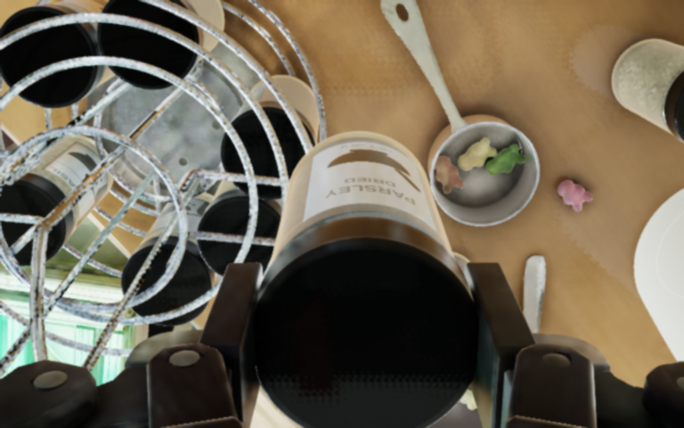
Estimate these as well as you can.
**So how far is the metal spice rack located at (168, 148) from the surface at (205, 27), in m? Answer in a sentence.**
As the crow flies, the metal spice rack located at (168, 148) to the surface at (205, 27) is 0.190 meters.

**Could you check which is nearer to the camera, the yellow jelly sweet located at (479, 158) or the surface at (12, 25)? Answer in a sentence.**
The yellow jelly sweet located at (479, 158) and the surface at (12, 25) differ in depth, and the closer of them is the surface at (12, 25).

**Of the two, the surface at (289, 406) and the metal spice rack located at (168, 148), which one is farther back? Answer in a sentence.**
For the surface at (289, 406) versus the metal spice rack located at (168, 148), the deeper object is the metal spice rack located at (168, 148).

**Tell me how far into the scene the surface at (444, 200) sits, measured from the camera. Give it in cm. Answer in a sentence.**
The distance from the camera to the surface at (444, 200) is 45.2 centimeters.

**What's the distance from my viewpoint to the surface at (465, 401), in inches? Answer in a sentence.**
The camera is separated from the surface at (465, 401) by 19.6 inches.

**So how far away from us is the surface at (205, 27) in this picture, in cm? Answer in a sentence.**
The surface at (205, 27) lies at roughly 25.7 centimeters from the camera.

